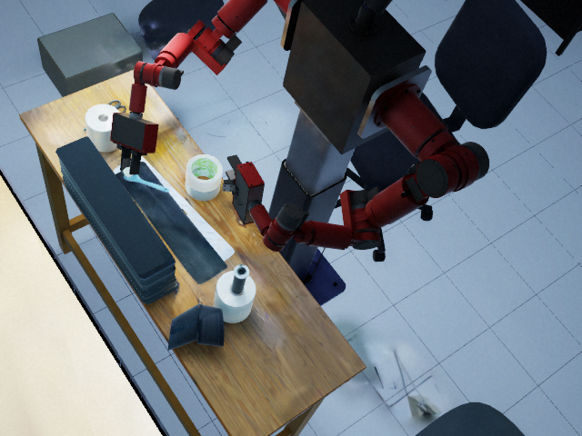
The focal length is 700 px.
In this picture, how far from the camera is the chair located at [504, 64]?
around 2.47 meters

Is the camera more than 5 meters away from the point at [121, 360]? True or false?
false

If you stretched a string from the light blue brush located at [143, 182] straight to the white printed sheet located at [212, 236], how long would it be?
around 0.25 meters

